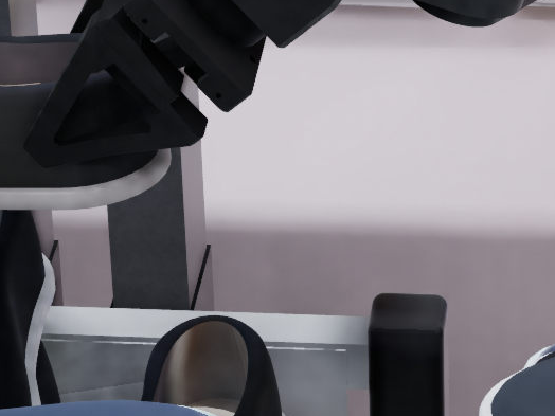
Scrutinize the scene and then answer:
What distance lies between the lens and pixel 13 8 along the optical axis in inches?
87.29

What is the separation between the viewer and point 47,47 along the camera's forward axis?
5.584 ft

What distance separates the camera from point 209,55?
1.62 meters

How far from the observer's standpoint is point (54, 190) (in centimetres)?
167.4

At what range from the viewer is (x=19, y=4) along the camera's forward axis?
7.336ft

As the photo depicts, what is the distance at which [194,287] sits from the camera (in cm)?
230.9

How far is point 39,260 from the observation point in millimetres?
1812

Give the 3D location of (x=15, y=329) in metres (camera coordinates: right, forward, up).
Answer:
(-0.116, 1.717, -0.054)

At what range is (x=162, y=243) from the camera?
89.41 inches

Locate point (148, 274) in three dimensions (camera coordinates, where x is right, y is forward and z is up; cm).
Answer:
(-7.6, 228.3, -3.9)

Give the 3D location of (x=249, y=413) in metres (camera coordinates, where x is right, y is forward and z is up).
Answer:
(-0.013, 1.726, -0.092)

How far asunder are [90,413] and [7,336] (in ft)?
0.88

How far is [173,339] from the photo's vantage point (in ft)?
5.85
